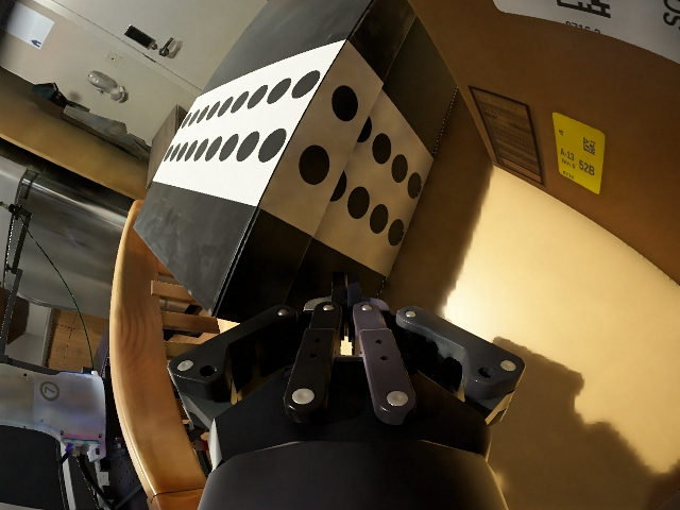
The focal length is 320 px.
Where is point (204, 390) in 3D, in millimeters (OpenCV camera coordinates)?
(-43, 43, 88)

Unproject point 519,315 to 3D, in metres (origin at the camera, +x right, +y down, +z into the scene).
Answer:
(0.108, 0.036, 0.167)

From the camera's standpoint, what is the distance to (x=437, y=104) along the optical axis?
0.226 m

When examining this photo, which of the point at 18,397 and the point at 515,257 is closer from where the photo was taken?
the point at 515,257

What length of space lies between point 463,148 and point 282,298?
7.00 inches

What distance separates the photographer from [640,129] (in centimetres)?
6.6

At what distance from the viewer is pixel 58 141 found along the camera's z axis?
41.36 inches

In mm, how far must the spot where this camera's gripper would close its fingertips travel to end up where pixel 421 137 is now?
127

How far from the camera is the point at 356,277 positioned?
6.63 inches

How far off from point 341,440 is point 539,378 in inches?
5.40

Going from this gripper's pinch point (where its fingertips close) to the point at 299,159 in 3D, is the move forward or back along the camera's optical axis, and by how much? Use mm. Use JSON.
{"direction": "back", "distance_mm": 38}

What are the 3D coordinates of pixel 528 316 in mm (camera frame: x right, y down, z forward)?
(112, 36, 163)

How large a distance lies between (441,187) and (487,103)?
92 millimetres

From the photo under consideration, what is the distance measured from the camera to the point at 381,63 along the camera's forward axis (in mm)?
164

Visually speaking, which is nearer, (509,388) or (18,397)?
(509,388)

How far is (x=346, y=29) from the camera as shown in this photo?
0.147m

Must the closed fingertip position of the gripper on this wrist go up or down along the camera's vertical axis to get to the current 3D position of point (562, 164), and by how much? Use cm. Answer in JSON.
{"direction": "up", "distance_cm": 6.6}

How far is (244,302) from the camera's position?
0.465ft

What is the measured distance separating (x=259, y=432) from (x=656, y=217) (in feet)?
0.584

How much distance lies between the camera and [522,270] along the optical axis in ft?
0.569

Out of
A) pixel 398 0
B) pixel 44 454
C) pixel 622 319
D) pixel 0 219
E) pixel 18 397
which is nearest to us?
pixel 622 319

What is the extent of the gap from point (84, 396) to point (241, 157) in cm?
55.0

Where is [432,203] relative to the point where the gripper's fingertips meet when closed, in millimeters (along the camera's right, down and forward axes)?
(67, -58, 47)

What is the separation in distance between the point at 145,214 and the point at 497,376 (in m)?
0.303

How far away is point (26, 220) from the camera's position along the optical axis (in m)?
0.641

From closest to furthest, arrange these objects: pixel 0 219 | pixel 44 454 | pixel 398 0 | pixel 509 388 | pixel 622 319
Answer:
pixel 509 388 → pixel 622 319 → pixel 398 0 → pixel 44 454 → pixel 0 219

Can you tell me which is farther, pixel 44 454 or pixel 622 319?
pixel 44 454
